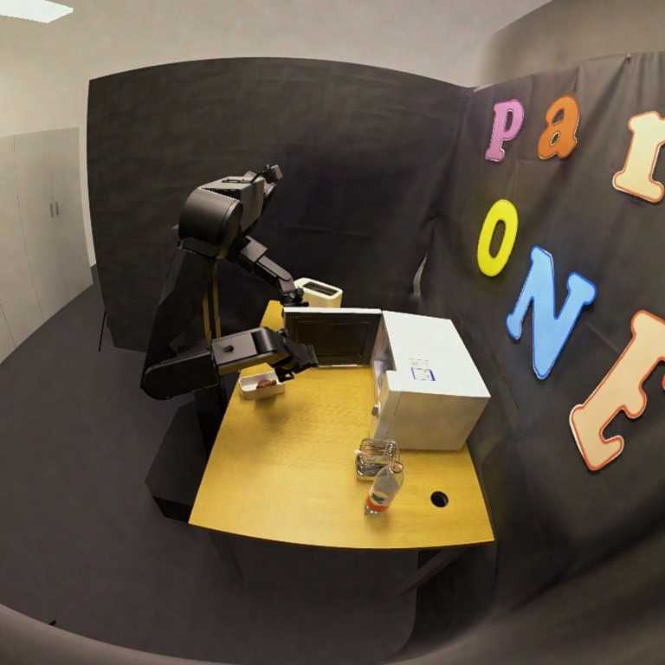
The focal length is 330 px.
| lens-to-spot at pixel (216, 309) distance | 1052 mm |
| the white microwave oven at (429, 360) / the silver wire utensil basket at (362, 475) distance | 385 mm |
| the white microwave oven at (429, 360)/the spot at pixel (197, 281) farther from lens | the white microwave oven at (429, 360) |
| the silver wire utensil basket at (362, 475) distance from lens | 858 mm |
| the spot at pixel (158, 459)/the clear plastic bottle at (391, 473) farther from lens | the spot at pixel (158, 459) |
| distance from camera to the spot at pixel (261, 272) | 1281 mm |
